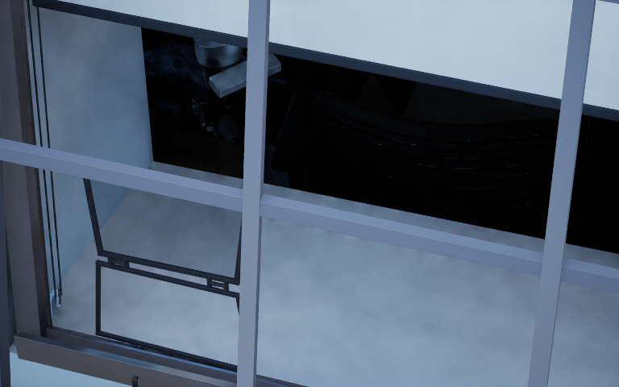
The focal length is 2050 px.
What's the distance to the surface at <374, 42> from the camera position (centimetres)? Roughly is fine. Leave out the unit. 262
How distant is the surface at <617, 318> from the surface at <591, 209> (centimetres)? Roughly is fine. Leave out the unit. 40
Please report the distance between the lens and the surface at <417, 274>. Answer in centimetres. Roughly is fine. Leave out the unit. 317
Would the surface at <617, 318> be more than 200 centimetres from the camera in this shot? yes
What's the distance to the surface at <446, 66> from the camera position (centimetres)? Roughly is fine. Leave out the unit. 260
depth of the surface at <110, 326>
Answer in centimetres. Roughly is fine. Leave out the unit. 307
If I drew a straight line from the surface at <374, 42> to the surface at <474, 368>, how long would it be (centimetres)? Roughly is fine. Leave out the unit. 60
